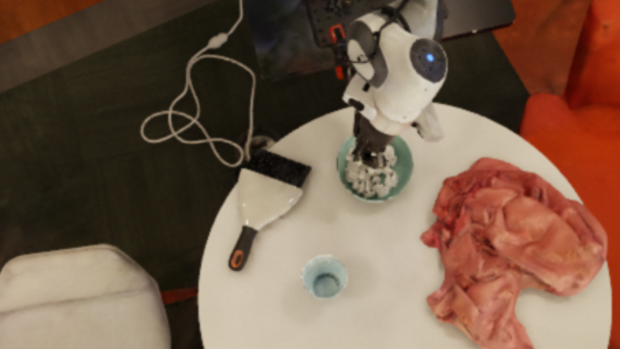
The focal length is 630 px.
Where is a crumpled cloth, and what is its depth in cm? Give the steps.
Pixel: (497, 240)
Edge pixels: (453, 325), (550, 184)
Apparent span = √((550 - 453)² + (325 - 184)²) = 171 px
Actual span ≈ 39.1 cm
Depth = focal length · actual span / apparent span = 630 · 39.1 / 171 = 144.1 cm
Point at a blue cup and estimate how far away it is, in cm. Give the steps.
Pixel: (329, 285)
Edge pixels: (301, 277), (347, 277)
Apparent span = 347 - 301 = 46 px
Actual span ≈ 9.5 cm
Depth = focal length · actual span / apparent span = 630 · 9.5 / 46 = 130.1 cm
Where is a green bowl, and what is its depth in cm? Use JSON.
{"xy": [401, 151], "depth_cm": 143.3}
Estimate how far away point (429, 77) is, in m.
0.98
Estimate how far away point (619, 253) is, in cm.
174.8
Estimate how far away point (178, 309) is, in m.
2.13
